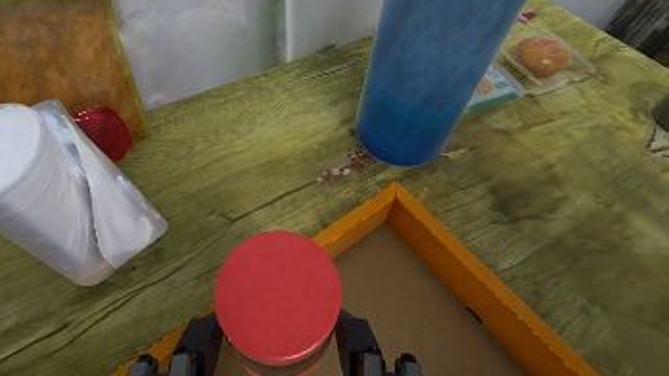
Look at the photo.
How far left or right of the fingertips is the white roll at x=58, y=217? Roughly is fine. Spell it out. Left by sixteen centimetres.
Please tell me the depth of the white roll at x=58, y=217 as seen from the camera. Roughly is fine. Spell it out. Twenty-five centimetres.
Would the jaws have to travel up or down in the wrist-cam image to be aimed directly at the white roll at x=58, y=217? Up.
